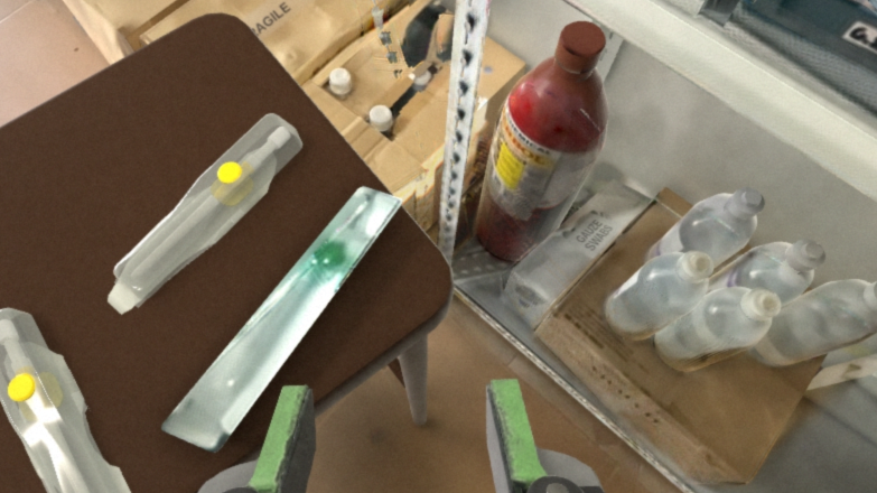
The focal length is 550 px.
<question>The clear bottle near (x=726, y=319) and the packet near (x=313, y=292): which is further from the camera? Format: JSON</question>
<answer>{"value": "clear bottle"}</answer>
<question>Does the packet near (x=313, y=292) have a width larger than 10 millimeters? Format: JSON</question>
<answer>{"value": true}</answer>
<question>Who is nearer to the camera, the white packet near (x=54, y=454) or the dark red bottle near (x=532, y=185)? Format: JSON</question>
<answer>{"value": "white packet"}</answer>
